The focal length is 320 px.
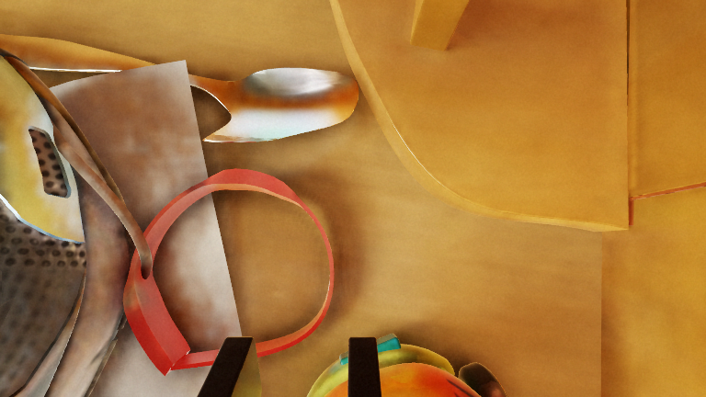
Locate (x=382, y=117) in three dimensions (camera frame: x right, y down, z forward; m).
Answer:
(0.015, -0.041, 0.162)

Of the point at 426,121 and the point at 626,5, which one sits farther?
the point at 626,5

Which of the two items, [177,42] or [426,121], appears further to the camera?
[177,42]

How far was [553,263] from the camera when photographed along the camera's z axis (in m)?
0.165

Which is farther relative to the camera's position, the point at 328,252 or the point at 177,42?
the point at 177,42

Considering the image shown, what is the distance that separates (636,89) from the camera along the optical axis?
15.8cm

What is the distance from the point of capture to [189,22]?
0.181m

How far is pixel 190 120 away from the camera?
15.7 centimetres

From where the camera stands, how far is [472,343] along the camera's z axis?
0.515 feet

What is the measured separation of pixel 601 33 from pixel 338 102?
14.0cm

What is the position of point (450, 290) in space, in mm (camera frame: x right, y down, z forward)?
(49, 46, 161)

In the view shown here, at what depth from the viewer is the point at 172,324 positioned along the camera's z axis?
5.75 inches

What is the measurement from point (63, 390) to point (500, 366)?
18.4cm

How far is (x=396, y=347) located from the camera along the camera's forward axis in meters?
0.136

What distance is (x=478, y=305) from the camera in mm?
160

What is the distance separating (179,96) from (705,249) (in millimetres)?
229

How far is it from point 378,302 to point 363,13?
0.146 meters

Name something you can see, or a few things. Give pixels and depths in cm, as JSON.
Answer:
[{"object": "red wristband", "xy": [210, 185], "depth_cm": 13.9}]
